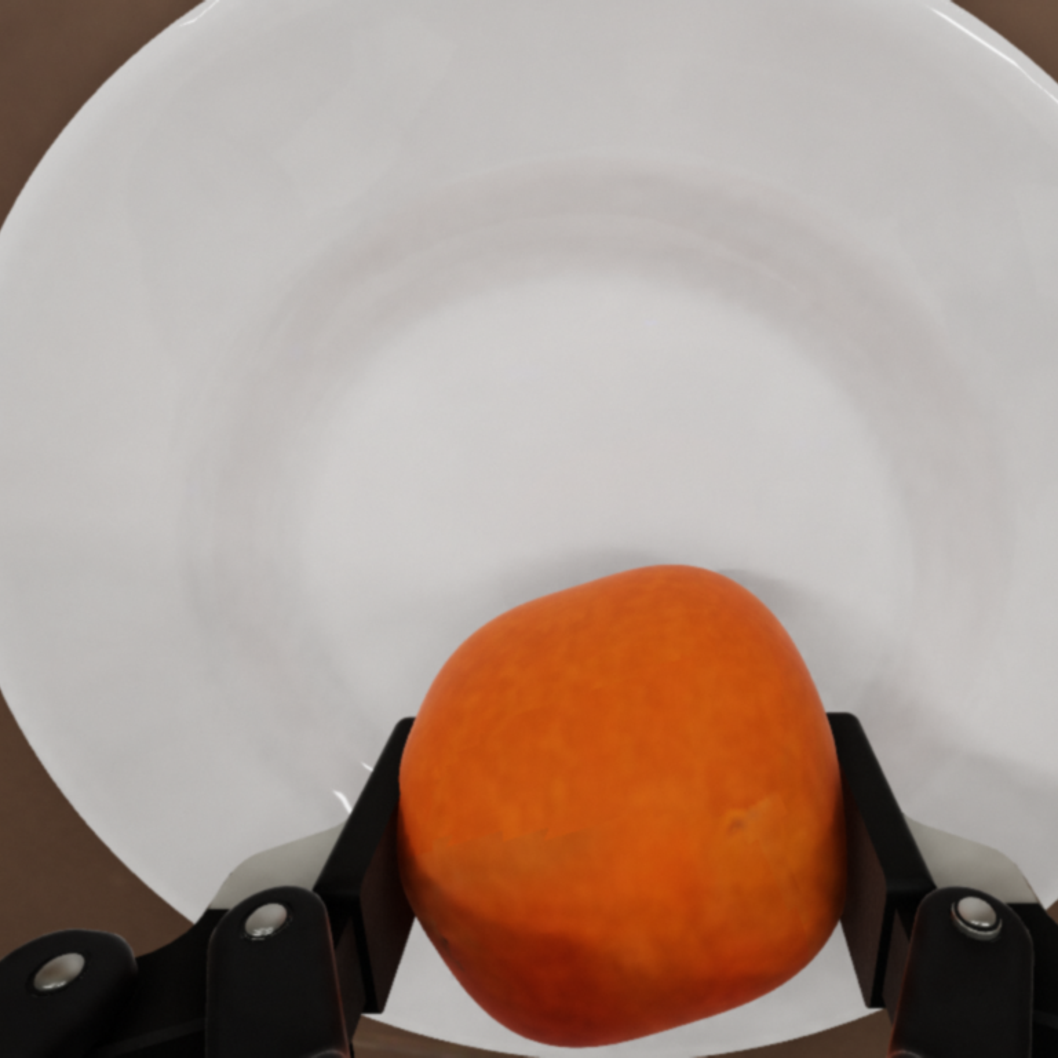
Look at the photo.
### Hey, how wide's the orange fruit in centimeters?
about 6.1 centimetres

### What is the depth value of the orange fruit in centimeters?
about 9.1 centimetres

